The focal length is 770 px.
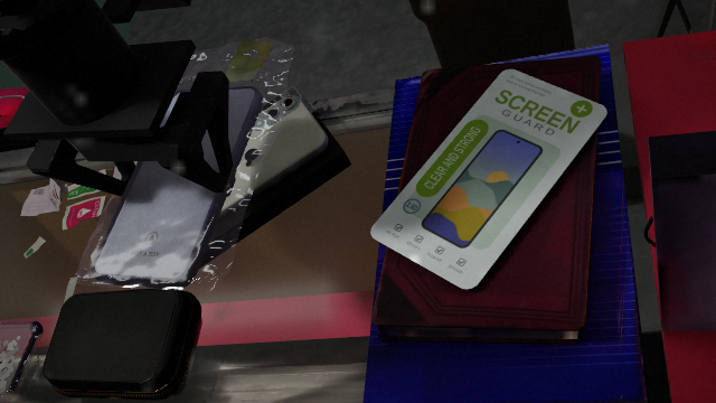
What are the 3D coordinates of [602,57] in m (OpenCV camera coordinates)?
(0.183, -0.108, 0.579)

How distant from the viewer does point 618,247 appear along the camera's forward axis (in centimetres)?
48.5

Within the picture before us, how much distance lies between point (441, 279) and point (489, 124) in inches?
4.71

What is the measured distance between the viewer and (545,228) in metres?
0.483

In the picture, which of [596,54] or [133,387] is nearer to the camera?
[133,387]

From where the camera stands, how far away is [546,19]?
0.904 meters

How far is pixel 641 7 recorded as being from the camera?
2057 millimetres

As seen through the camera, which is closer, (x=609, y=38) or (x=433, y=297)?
(x=433, y=297)

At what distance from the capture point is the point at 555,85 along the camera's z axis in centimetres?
54.4

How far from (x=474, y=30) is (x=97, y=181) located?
56.1 centimetres

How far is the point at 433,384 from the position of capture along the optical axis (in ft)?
1.550

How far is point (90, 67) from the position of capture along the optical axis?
1.311 feet

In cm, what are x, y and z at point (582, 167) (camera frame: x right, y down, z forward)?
(14.5, -2.2, 50.0)

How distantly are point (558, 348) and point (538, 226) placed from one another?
76 mm

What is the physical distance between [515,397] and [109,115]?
0.279m

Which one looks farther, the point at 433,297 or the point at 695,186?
the point at 433,297

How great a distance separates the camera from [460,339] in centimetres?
48.1
